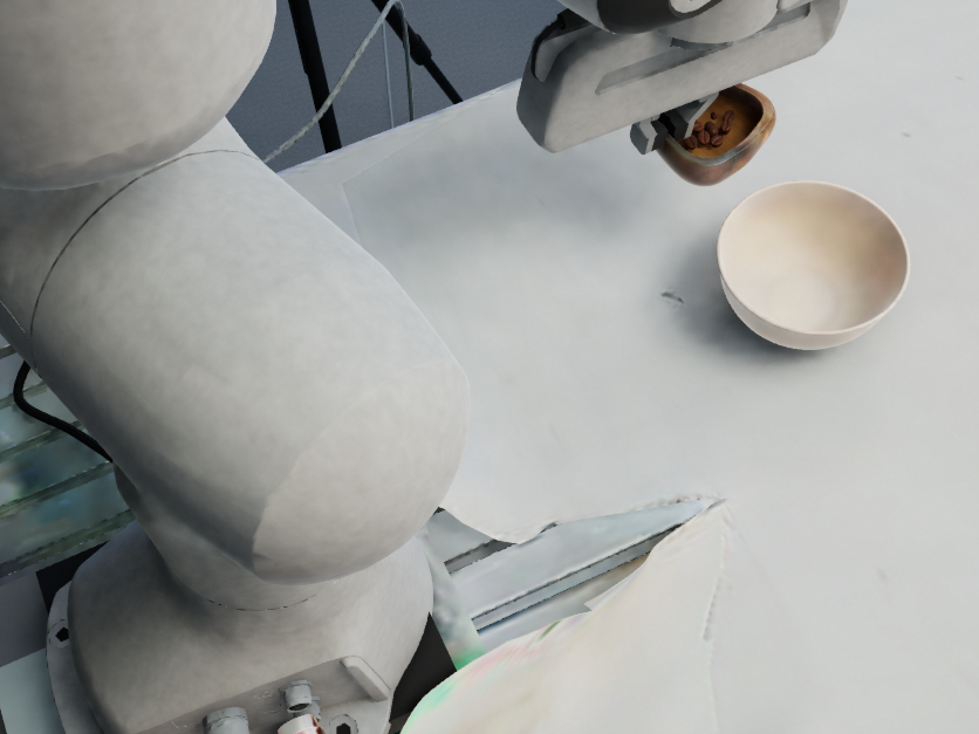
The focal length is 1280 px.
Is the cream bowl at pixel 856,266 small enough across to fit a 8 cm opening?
No.
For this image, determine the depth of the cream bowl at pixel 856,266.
Somewhere near 85.0 cm.
